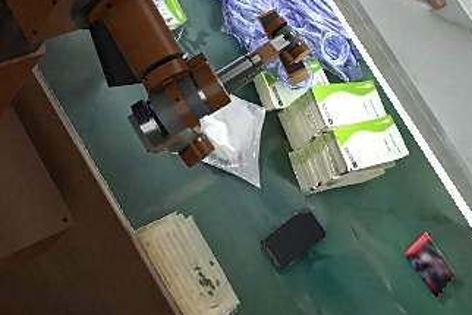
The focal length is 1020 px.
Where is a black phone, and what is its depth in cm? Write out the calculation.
Position in the image: (301, 223)
Opposite edges: (283, 223), (305, 253)
Size in pixels = √((305 - 283)² + (253 - 223)²) = 37 px
Physical size ≈ 7.9 cm
Depth = focal length · physical size / size in pixels = 1020 · 7.9 / 37 = 217.8 cm
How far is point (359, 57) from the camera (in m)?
2.585
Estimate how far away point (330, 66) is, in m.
2.478
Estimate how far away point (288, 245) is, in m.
2.192
